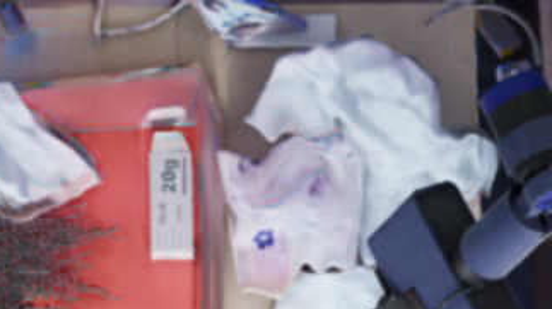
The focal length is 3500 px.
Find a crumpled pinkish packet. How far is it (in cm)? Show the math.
Position in the image: (267, 221)
Endpoints: (229, 227), (358, 204)
Size in the image = √((358 − 229)² + (227 − 204)²) = 131 px
True size ≈ 11.7 cm
Distance = focal length × true size / size in the image = 3500 × 11.7 / 131 = 312.6 cm
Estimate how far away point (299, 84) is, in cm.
311.9
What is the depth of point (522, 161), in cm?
268.1
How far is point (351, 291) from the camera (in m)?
3.069
